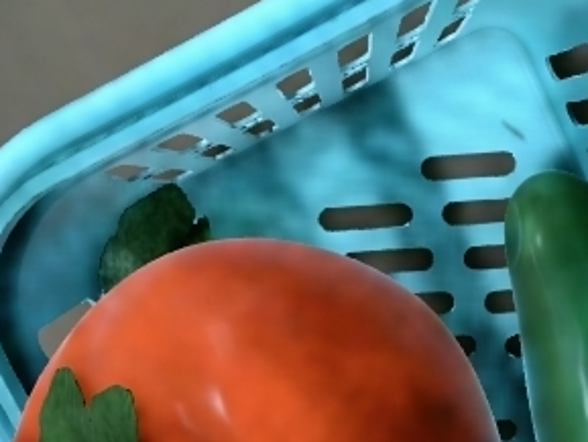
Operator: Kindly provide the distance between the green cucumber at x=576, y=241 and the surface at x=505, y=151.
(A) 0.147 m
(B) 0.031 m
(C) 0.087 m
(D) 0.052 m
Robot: (D)
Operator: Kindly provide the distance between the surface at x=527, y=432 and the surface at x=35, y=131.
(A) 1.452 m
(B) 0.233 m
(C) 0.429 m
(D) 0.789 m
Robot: (B)
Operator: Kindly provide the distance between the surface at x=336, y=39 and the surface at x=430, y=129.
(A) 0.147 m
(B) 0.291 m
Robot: (A)
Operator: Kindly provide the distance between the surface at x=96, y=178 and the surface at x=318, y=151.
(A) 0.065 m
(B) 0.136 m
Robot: (B)
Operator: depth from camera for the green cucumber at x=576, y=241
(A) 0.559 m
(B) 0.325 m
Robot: (B)
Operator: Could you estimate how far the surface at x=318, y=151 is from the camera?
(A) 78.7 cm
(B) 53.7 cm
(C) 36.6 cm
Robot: (C)
